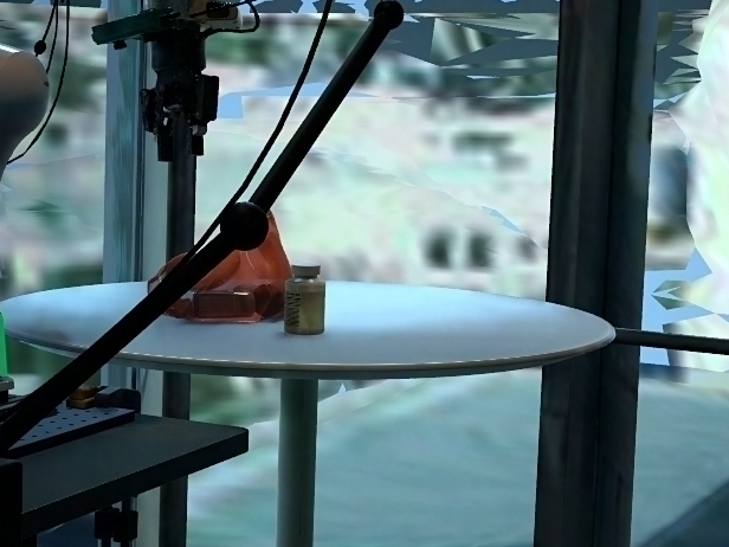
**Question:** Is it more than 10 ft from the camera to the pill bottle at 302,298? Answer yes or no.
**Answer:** no

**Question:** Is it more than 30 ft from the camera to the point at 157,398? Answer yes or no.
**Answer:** no

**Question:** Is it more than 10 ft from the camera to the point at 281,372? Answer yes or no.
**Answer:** no

